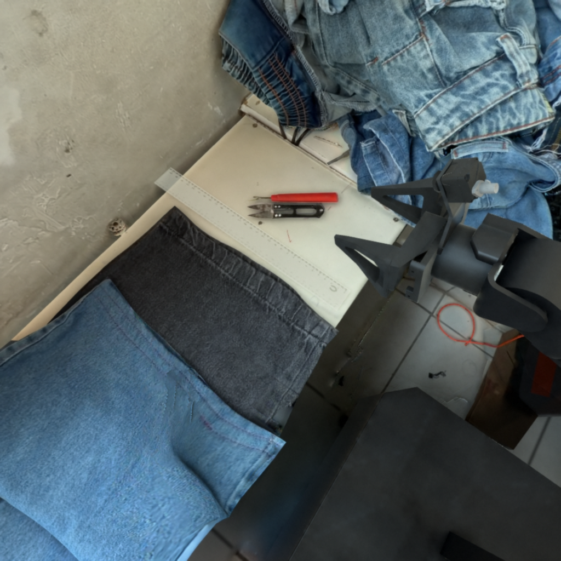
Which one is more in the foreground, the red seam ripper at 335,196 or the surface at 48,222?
the surface at 48,222

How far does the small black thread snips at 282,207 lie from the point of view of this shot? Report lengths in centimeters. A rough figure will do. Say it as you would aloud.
fifty-one centimetres

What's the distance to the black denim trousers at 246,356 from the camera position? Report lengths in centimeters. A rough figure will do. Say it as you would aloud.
forty-three centimetres

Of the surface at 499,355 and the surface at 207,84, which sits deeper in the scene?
the surface at 499,355

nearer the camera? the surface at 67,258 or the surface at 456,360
the surface at 67,258

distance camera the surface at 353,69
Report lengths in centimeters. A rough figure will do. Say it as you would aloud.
forty-six centimetres

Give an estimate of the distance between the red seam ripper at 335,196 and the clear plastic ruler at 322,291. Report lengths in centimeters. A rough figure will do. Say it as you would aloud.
fourteen centimetres

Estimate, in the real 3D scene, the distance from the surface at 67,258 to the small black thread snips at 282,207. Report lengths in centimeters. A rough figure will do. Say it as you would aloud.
twenty-eight centimetres

